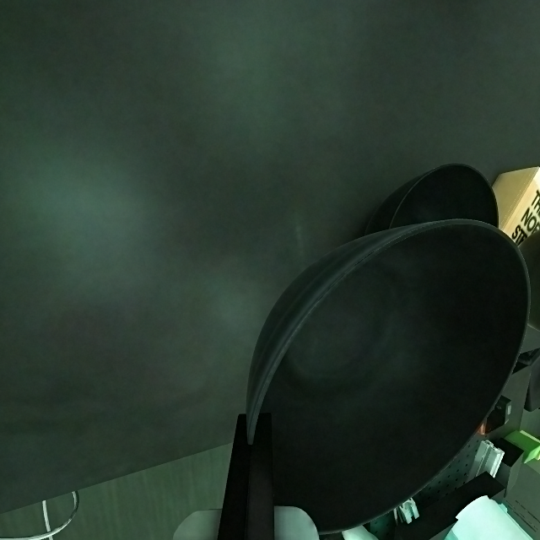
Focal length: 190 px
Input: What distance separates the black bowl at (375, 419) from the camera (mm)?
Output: The depth is 153 millimetres.
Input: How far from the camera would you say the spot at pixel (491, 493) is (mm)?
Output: 344 millimetres from the camera.
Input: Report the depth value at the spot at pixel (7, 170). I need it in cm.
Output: Looks like 15.0 centimetres.
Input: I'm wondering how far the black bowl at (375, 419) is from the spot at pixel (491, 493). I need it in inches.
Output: It's about 18.2 inches.
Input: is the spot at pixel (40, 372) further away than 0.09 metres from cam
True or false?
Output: true
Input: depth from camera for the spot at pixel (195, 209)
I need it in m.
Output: Looks like 0.193 metres.
